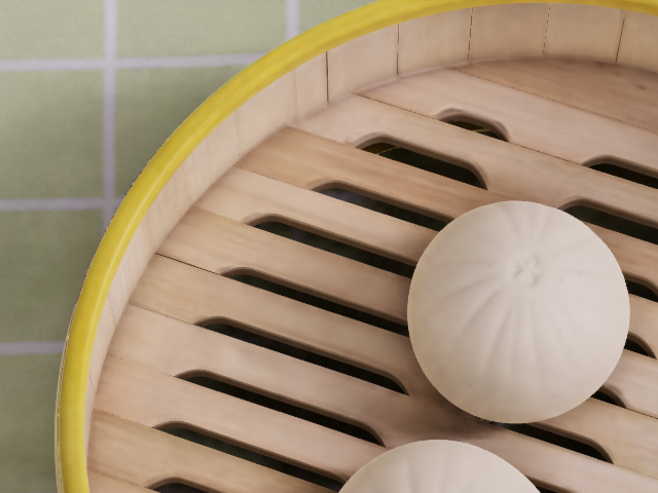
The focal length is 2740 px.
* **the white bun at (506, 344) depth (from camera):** 0.612m.
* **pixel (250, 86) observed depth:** 0.631m.
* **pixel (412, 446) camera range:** 0.609m.
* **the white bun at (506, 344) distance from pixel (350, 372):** 0.071m.
